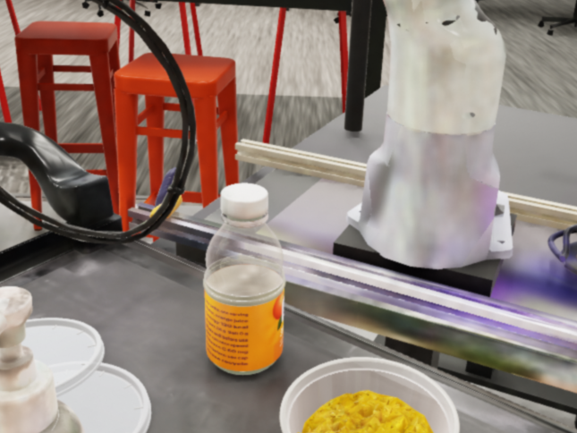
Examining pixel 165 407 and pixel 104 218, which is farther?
pixel 104 218

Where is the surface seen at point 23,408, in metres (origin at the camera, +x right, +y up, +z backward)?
(-0.101, -0.074, -0.281)

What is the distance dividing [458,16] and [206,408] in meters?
0.409

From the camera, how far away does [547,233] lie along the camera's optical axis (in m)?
0.861

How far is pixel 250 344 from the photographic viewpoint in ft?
1.779

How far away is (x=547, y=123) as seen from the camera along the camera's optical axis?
4.344ft

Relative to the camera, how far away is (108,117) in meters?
2.357

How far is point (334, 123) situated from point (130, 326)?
2.461ft

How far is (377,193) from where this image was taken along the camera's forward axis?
0.730 meters

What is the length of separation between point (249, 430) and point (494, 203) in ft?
1.136

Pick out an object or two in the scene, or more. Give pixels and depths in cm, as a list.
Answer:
- clear bottle [253, 250]: 51.6 cm

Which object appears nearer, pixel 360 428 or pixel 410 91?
pixel 360 428

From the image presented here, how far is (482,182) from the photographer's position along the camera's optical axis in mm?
688

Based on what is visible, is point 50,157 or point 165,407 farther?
point 50,157

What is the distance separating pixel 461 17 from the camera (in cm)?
63.7

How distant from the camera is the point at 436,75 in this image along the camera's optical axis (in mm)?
632

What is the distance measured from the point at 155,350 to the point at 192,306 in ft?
0.223

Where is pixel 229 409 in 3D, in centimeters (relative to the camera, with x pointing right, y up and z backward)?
(-4.3, -14.2, -52.8)
